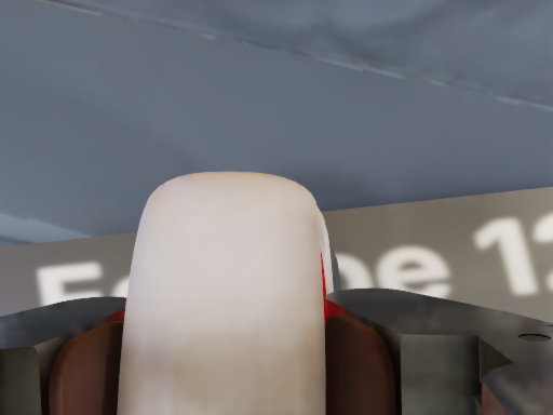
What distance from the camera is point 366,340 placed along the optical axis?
0.125 metres

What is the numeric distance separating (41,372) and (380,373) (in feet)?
0.204

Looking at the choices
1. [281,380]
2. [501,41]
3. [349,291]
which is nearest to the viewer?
[281,380]

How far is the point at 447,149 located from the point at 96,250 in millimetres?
138

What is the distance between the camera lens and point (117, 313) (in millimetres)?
145

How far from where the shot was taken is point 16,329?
5.17 inches

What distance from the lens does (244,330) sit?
0.410 ft

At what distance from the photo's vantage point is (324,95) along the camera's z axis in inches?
10.10

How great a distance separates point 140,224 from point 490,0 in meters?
0.190

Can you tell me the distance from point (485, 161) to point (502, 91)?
0.030 meters

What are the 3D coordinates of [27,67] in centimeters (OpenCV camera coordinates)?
(-10.0, -5.6, 26.0)

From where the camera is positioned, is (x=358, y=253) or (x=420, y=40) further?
(x=420, y=40)

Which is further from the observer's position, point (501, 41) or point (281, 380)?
point (501, 41)

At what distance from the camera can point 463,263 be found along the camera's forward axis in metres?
0.236

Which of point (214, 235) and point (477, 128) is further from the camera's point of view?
point (477, 128)

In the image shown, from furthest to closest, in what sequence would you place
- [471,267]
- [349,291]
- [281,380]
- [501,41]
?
[501,41] > [471,267] > [349,291] > [281,380]

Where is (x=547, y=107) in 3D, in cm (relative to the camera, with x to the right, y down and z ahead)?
(10.6, -3.9, 25.5)

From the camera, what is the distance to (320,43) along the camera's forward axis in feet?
0.855

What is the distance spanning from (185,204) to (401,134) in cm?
13.7

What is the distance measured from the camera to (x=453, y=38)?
260 millimetres

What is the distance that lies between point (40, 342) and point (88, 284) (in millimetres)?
118

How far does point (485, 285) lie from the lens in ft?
0.768

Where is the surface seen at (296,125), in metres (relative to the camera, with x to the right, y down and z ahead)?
(0.008, -0.032, 0.254)
